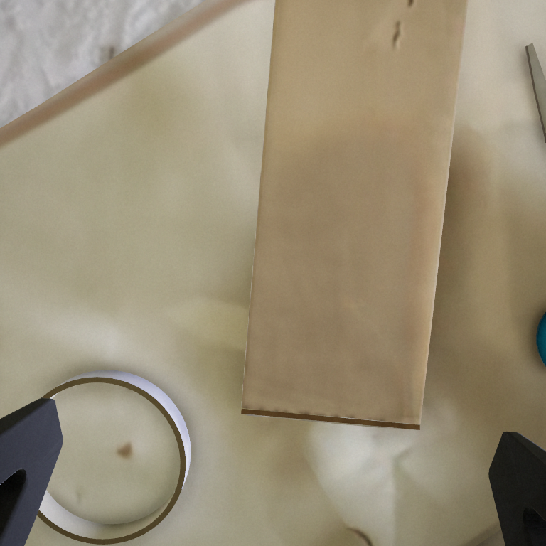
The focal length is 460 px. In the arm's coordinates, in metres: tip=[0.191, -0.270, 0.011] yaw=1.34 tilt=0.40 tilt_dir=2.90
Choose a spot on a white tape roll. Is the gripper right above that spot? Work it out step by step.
White tape roll: at (77, 528)
Spot straight below the gripper: (277, 368)
Offset right in the picture ≈ -0.090 m
Offset up in the picture ≈ -0.100 m
Picture right, in the arm's axes = (cos(yaw), sin(yaw)) = (cos(1.34), sin(1.34)) = (0.229, 0.973)
Picture up, in the arm's axes = (-sin(yaw), cos(yaw)) = (-0.973, 0.229)
Move = offset right * picture right + offset up * picture up = -0.090 * (0.229, 0.973) + (-0.100) * (-0.973, 0.229) = (0.077, -0.110) m
New position = tip + move = (0.191, -0.270) + (0.077, -0.110) = (0.268, -0.380) m
Distance to move = sqrt(0.077^2 + (-0.110)^2) = 0.134 m
Lined up (within 0.02 m)? 0.134 >= 0.02, so no
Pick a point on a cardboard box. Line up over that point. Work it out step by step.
Cardboard box: at (333, 242)
Spot straight below the gripper: (277, 368)
Offset right in the picture ≈ 0.016 m
Offset up in the picture ≈ 0.045 m
Picture right, in the arm's axes = (cos(yaw), sin(yaw)) = (cos(1.34), sin(1.34)) = (0.229, 0.973)
Picture up, in the arm's axes = (-sin(yaw), cos(yaw)) = (-0.973, 0.229)
Move = offset right * picture right + offset up * picture up = 0.016 * (0.229, 0.973) + 0.045 * (-0.973, 0.229) = (-0.040, 0.026) m
New position = tip + move = (0.191, -0.270) + (-0.040, 0.026) = (0.151, -0.244) m
Distance to move = sqrt((-0.040)^2 + 0.026^2) = 0.048 m
Lined up before moving (within 0.02 m)? 0.048 >= 0.02, so no
